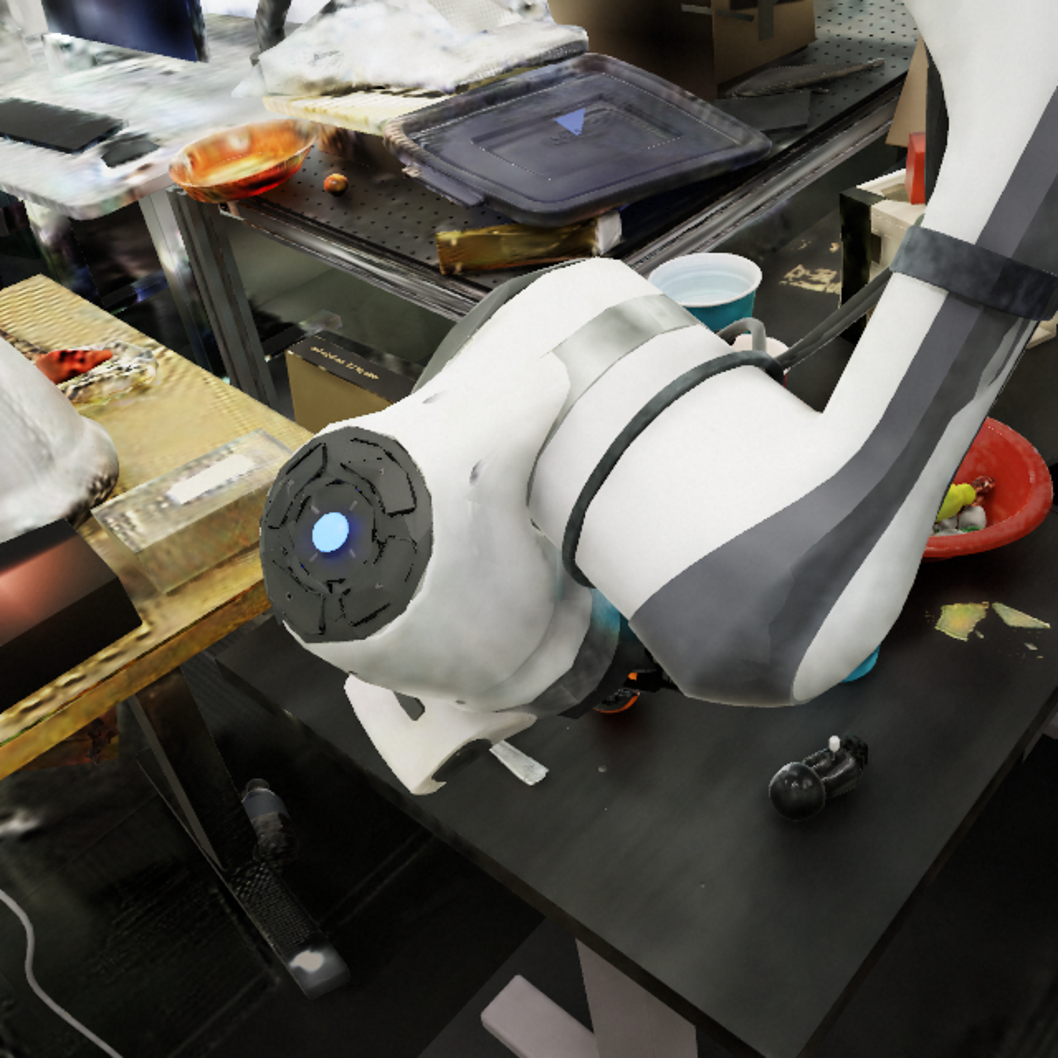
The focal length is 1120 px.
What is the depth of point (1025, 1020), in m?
1.28
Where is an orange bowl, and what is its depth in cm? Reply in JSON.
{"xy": [280, 147], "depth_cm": 141.2}
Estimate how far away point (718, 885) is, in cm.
63.1
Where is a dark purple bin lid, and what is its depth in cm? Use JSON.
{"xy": [622, 103], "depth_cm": 126.1}
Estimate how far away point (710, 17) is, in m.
1.28
